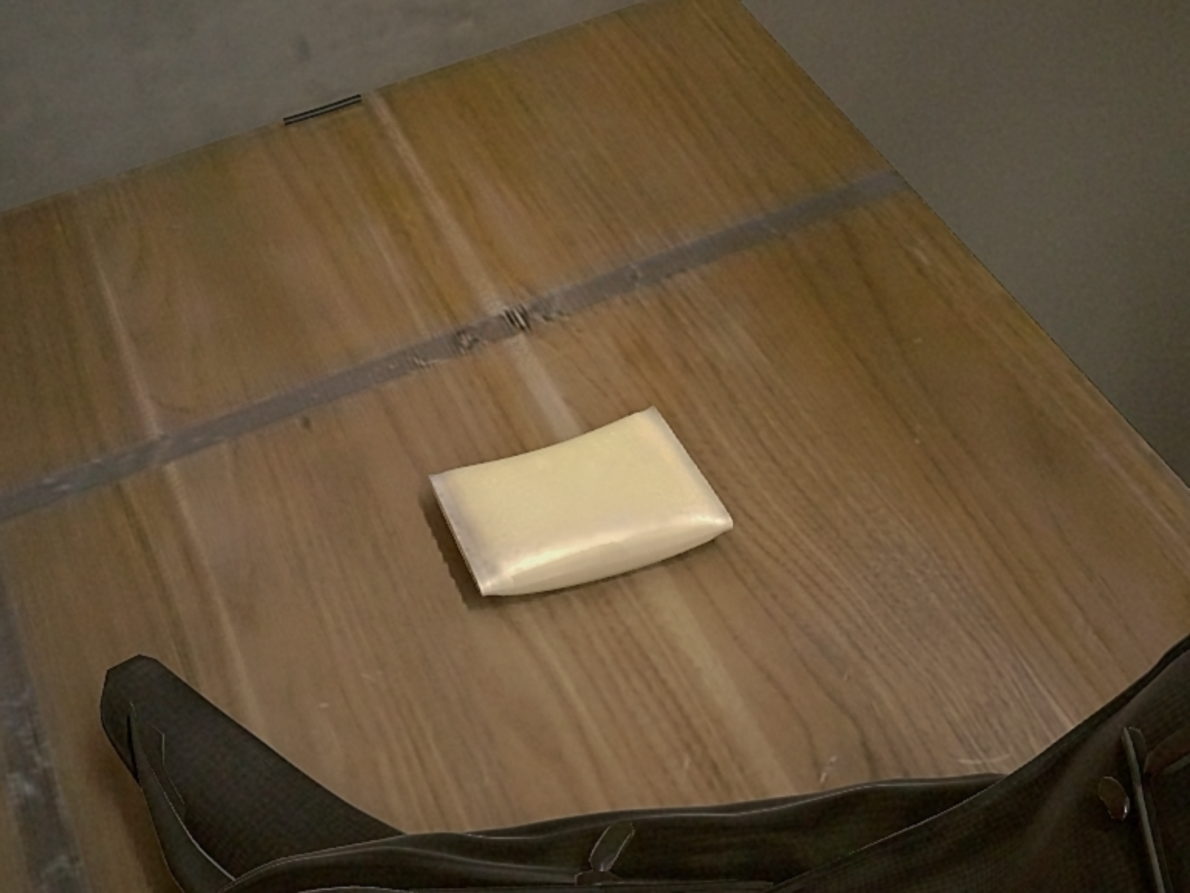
true length of the small cream-coloured packet at pixel (567, 510): 4 inches
